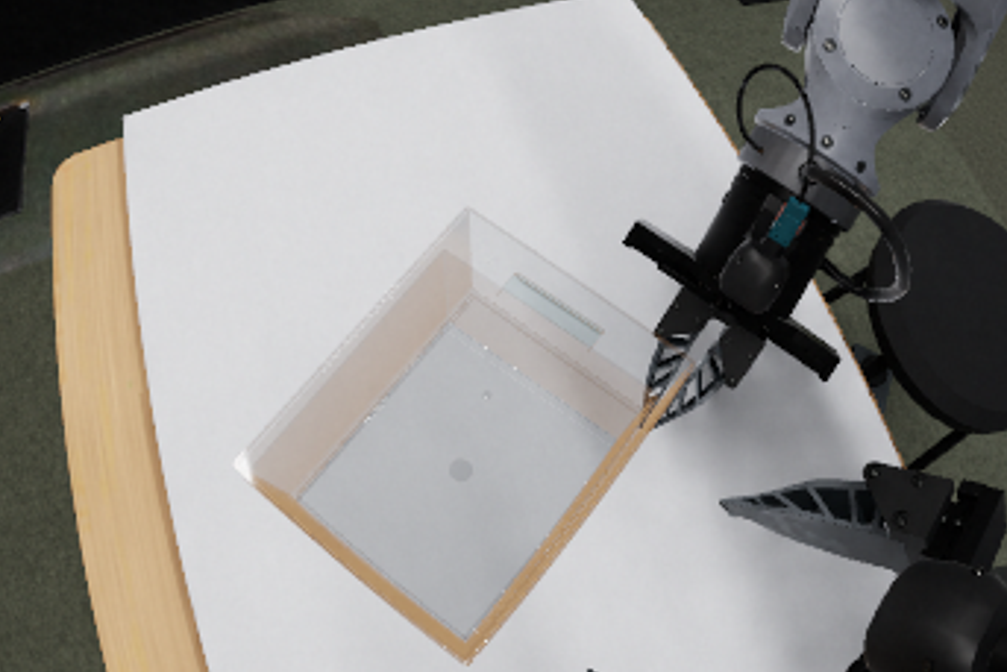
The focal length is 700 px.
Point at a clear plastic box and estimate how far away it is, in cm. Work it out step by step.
Location: (515, 453)
Edges: (346, 569), (584, 284)
Size in the image = √((584 - 346)² + (569 - 284)²) = 371 px
Real size ≈ 18.9 cm
Distance = focal length × real size / size in the image = 700 × 18.9 / 371 = 35.7 cm
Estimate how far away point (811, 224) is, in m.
0.325
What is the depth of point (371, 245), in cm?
51.9
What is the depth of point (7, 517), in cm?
107.9
